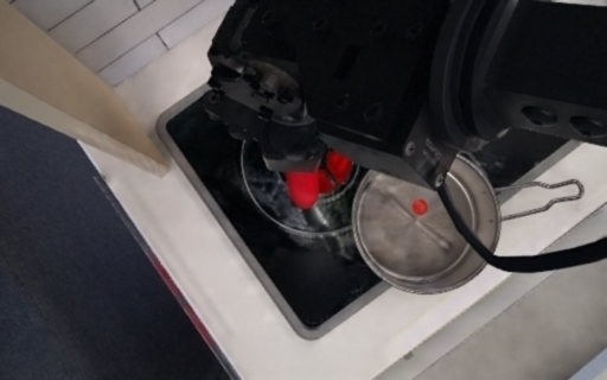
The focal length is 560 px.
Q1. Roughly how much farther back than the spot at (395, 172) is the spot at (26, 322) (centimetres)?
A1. Roughly 30.9 centimeters

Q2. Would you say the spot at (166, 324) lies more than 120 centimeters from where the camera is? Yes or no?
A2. No

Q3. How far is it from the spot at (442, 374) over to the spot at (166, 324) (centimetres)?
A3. Roughly 57.0 centimeters

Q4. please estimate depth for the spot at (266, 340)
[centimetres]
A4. Roughly 39.5 centimeters

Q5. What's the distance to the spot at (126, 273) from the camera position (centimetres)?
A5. Roughly 73.9 centimeters

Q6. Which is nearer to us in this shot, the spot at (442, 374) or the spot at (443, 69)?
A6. The spot at (443, 69)

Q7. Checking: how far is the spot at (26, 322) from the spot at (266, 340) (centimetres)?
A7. Roughly 22.2 centimeters

